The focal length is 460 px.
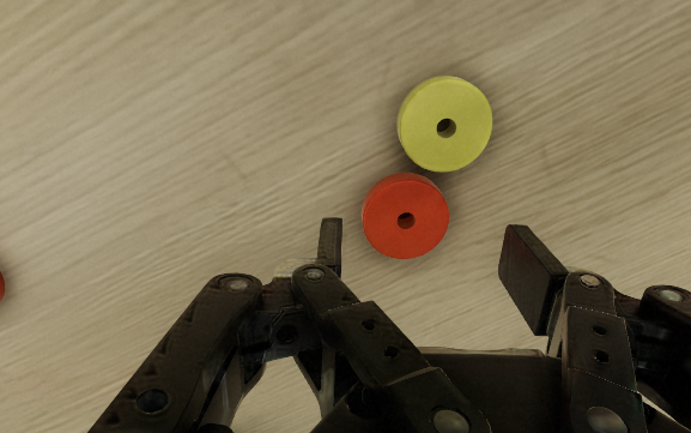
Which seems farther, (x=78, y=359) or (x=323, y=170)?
(x=78, y=359)

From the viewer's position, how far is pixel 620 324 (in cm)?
9.8

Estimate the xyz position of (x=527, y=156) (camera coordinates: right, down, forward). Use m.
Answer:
(0.076, -0.025, 0.192)

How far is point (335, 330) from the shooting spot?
95 mm

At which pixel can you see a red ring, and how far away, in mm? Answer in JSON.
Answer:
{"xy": [432, 204], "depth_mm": 188}

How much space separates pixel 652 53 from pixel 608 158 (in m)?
0.043

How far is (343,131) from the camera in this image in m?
0.187

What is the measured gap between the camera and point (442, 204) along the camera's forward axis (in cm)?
18.9

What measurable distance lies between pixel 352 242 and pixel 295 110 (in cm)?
6.2

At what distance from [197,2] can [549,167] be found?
0.498ft

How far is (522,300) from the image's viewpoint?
148 mm

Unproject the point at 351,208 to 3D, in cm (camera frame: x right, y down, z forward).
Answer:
(0.3, -0.4, 20.0)

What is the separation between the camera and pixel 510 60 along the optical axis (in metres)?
0.177

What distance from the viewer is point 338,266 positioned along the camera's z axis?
0.424ft

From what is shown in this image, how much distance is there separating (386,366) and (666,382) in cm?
7.8

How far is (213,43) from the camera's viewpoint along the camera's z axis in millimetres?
173

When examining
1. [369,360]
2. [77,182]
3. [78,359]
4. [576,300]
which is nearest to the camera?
[369,360]

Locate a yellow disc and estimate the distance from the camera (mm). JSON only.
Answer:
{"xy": [460, 146], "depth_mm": 179}

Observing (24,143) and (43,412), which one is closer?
(24,143)
